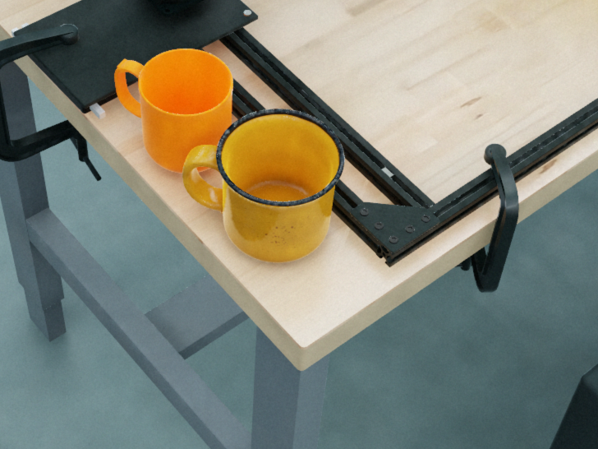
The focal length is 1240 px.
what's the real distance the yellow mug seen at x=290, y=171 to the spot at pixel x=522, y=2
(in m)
roughly 0.38 m

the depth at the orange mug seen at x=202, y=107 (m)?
roughly 1.21 m

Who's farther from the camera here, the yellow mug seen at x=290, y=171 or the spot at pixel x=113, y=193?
the spot at pixel x=113, y=193

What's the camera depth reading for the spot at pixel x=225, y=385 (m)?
roughly 2.00 m

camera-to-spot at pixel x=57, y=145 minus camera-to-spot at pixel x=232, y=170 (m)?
roughly 1.17 m

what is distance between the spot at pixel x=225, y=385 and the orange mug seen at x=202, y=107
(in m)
roughly 0.87 m

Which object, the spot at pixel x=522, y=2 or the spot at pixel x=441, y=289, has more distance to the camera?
the spot at pixel x=441, y=289

